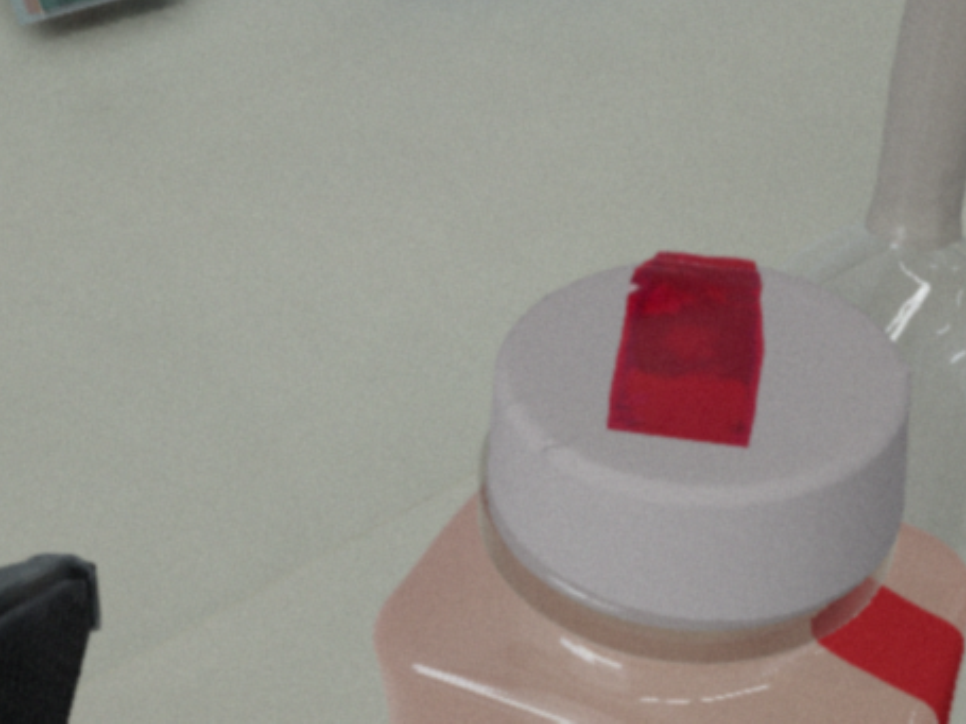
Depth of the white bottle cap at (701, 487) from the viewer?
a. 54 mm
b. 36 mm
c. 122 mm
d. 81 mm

c

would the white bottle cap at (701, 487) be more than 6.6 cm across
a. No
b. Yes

a

